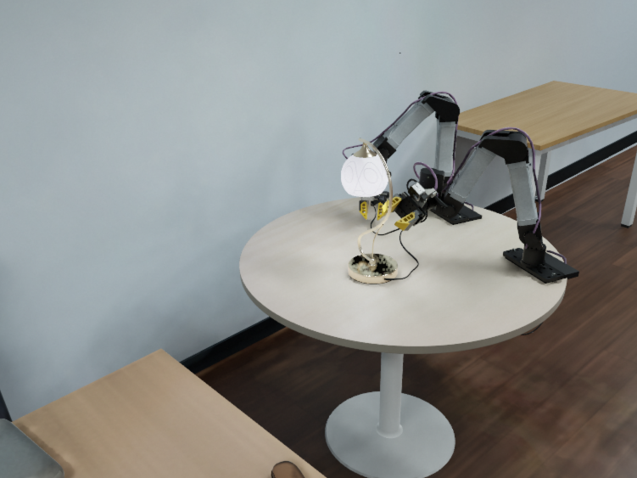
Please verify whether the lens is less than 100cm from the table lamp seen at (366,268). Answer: No
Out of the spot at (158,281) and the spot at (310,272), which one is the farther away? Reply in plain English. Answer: The spot at (158,281) is further.
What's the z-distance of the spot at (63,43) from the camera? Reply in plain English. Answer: Roughly 196cm from the viewpoint.
